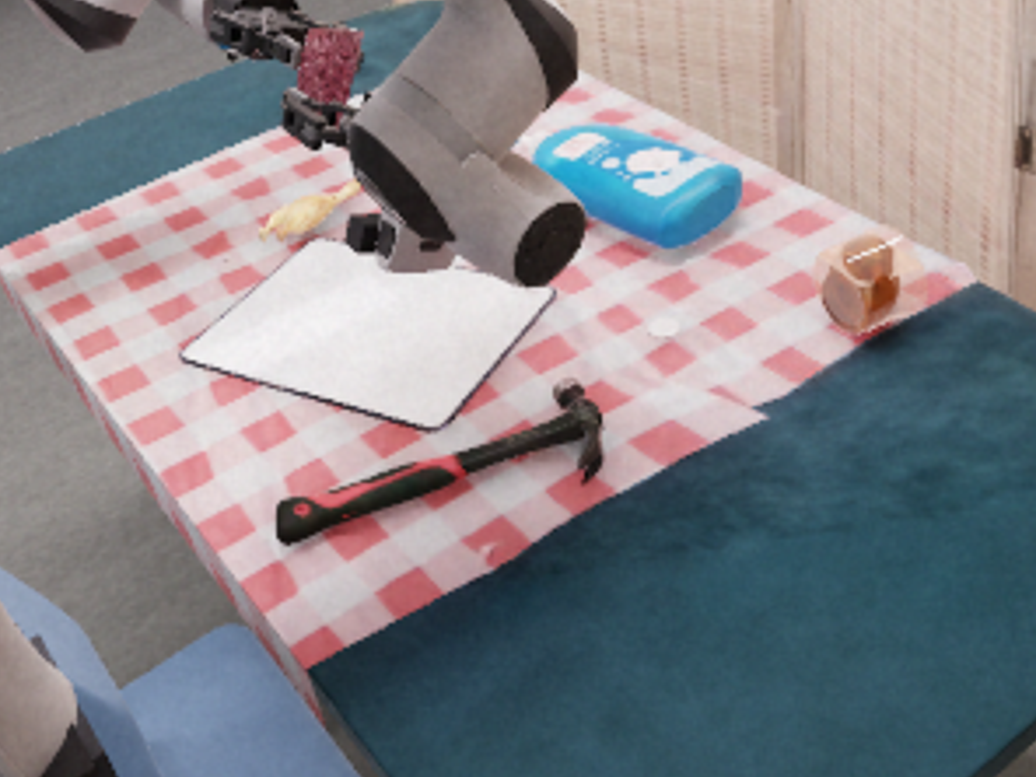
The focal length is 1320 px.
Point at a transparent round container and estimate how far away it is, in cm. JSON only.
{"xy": [855, 306], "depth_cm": 114.5}
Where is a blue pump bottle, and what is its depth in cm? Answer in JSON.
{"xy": [617, 162], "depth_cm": 135.7}
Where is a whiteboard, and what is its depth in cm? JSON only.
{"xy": [365, 344], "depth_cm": 124.9}
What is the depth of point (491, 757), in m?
0.861
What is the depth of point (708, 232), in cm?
132.4
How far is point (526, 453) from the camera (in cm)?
108.7
